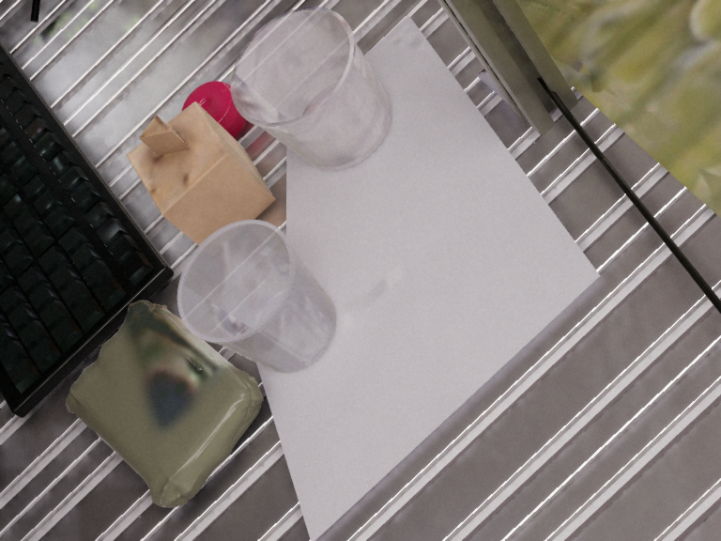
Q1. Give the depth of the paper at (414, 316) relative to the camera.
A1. Looks like 33.4 inches.

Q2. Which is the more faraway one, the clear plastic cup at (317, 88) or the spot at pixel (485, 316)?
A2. That would be the clear plastic cup at (317, 88).

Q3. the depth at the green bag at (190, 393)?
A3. I'd say 34.1 inches.

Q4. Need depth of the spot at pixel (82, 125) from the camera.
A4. 41.5 inches or so.

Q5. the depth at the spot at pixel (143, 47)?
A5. Estimated at 41.8 inches.

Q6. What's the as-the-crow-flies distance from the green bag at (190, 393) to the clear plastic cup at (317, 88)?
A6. Around 8.6 inches.

